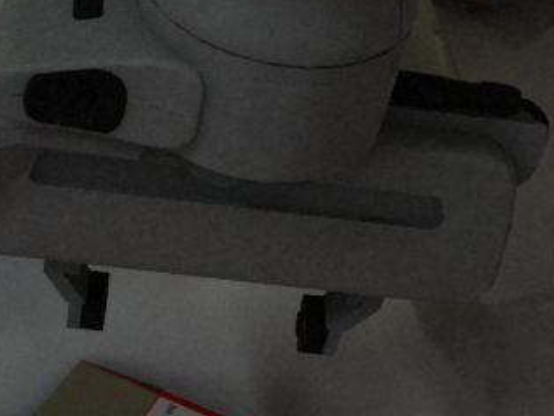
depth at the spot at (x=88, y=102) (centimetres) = 36.8
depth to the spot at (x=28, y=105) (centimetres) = 36.7
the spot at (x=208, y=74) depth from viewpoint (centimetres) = 35.4
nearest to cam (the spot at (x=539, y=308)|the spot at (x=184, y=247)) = spot at (x=184, y=247)
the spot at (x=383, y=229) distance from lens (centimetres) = 43.0
